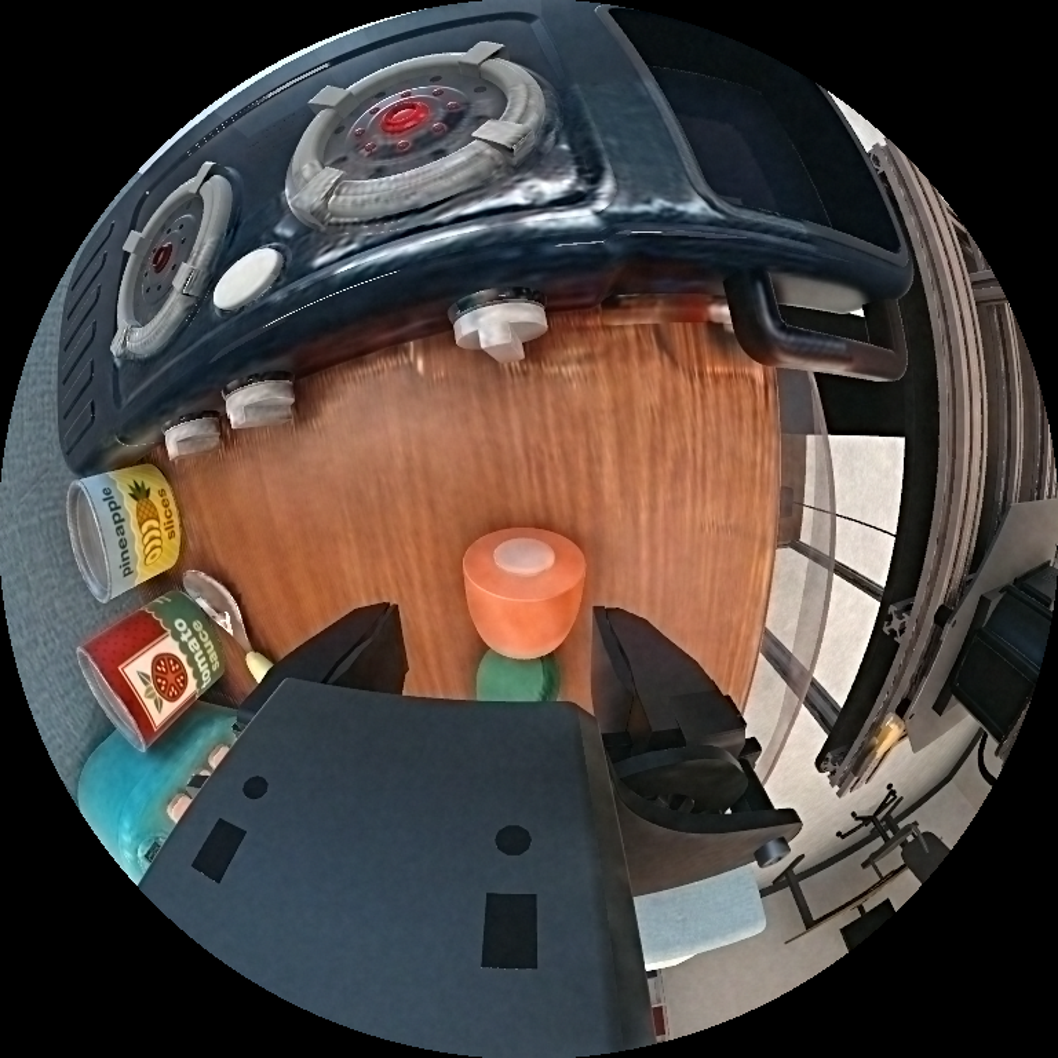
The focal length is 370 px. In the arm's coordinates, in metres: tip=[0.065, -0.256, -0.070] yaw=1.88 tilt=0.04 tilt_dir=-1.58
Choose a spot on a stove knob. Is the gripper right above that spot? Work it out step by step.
Stove knob: at (524, 321)
Spot straight below the gripper: (498, 627)
Offset right in the image ≈ 0.007 m
Offset up in the image ≈ 0.085 m
Image right, in the arm's axes = (cos(yaw), sin(yaw)) = (cos(1.88), sin(1.88)) = (-0.304, 0.953)
Image up, in the arm's axes = (-sin(yaw), cos(yaw)) = (-0.953, -0.304)
Move = offset right × image right + offset up × image up = 0.007 × (-0.304, 0.953) + 0.085 × (-0.953, -0.304) = (-0.083, -0.019) m
Target = tip + move = (0.065, -0.256) + (-0.083, -0.019) = (-0.018, -0.275) m
Length of the move = √((-0.083)² + (-0.019)²) = 0.085 m
Lined up (within 0.02 m)? 0.085 ≥ 0.02, so no
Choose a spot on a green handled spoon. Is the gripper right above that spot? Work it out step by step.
Green handled spoon: at (200, 590)
Spot straight below the gripper: (498, 627)
Offset right in the image ≈ -0.168 m
Offset up in the image ≈ -0.014 m, ignoring height (the point only appears above the landing spot because of the viewpoint)
Image right, in the arm's axes = (cos(yaw), sin(yaw)) = (cos(1.88), sin(1.88)) = (-0.304, 0.953)
Image up, in the arm's axes = (-sin(yaw), cos(yaw)) = (-0.953, -0.304)
Move = offset right × image right + offset up × image up = -0.168 × (-0.304, 0.953) + (-0.014) × (-0.953, -0.304) = (0.064, -0.156) m
Target = tip + move = (0.065, -0.256) + (0.064, -0.156) = (0.129, -0.412) m
Length of the move = √(0.064² + (-0.156)²) = 0.169 m
Lined up (within 0.02 m)? 0.169 ≥ 0.02, so no
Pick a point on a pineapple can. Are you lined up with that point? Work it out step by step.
Pineapple can: at (135, 539)
Spot straight below the gripper: (498, 627)
Offset right in the image ≈ -0.187 m
Offset up in the image ≈ 0.021 m
Image right, in the arm's axes = (cos(yaw), sin(yaw)) = (cos(1.88), sin(1.88)) = (-0.304, 0.953)
Image up, in the arm's axes = (-sin(yaw), cos(yaw)) = (-0.953, -0.304)
Move = offset right × image right + offset up × image up = -0.187 × (-0.304, 0.953) + 0.021 × (-0.953, -0.304) = (0.037, -0.185) m
Target = tip + move = (0.065, -0.256) + (0.037, -0.185) = (0.102, -0.441) m
Length of the move = √(0.037² + (-0.185)²) = 0.189 m
Lined up (within 0.02 m)? 0.189 ≥ 0.02, so no
